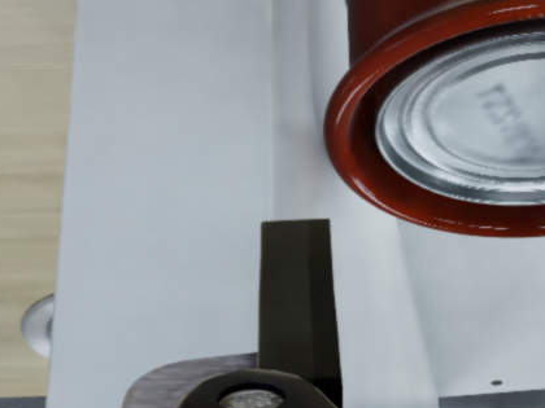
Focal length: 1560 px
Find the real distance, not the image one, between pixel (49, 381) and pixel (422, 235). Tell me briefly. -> About 293 millimetres apart.
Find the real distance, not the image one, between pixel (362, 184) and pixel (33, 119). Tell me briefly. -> About 221 millimetres apart.
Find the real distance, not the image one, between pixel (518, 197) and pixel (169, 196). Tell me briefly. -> About 119 millimetres apart.
